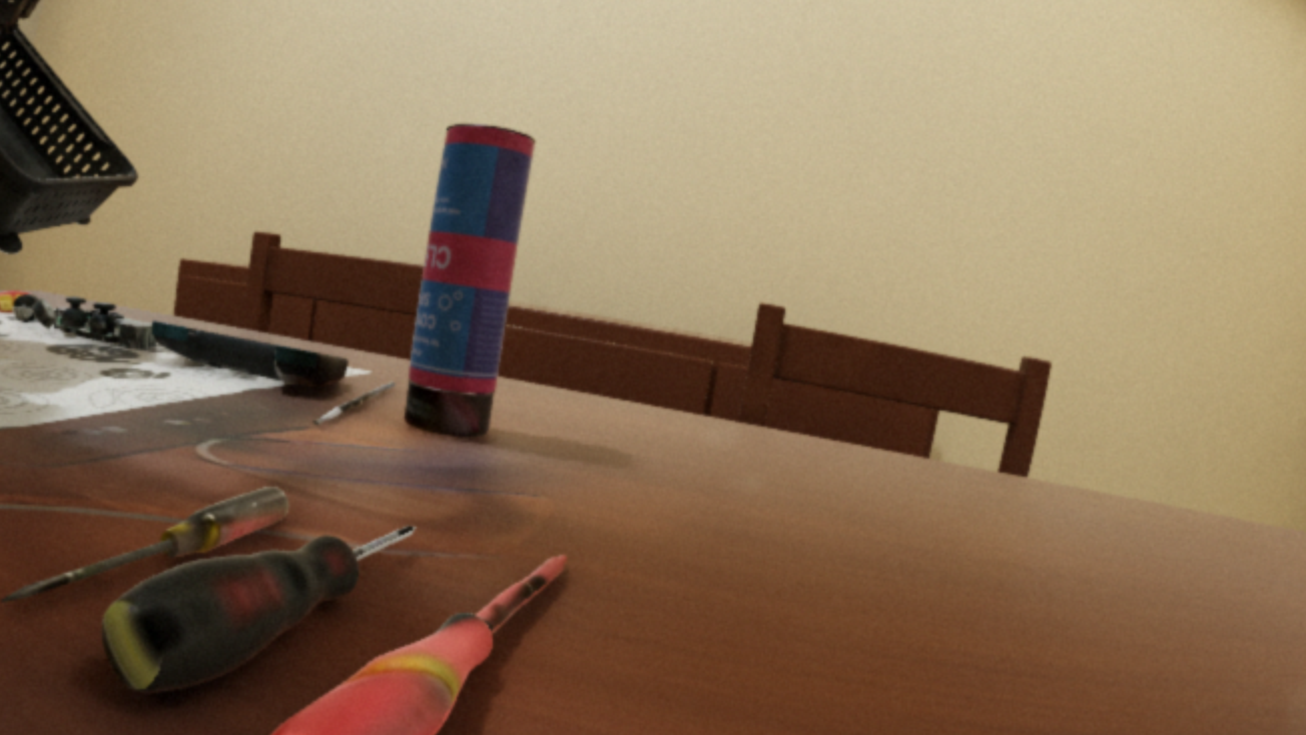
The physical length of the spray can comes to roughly 176 mm.
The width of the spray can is 52 mm.
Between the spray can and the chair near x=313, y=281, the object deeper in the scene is the chair.
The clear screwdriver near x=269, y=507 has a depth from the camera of 228 mm.
